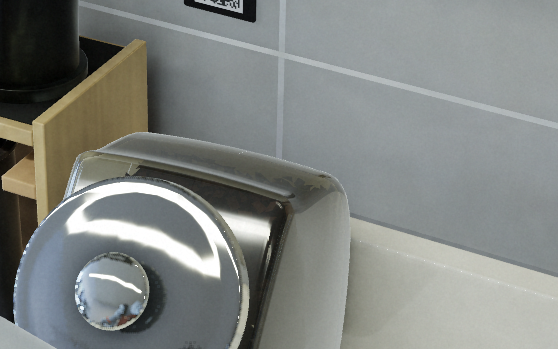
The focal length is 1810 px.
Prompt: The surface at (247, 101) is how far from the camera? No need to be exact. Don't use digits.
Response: one hundred twelve centimetres

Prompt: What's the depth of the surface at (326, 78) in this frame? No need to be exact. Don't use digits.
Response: one hundred eight centimetres

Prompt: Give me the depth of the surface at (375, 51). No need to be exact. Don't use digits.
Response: one hundred six centimetres

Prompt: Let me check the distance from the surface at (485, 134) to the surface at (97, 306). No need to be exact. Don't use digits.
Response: twenty-six centimetres

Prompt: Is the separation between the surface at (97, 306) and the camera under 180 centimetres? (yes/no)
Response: yes

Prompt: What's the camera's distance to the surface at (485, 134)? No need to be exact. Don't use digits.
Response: one hundred five centimetres

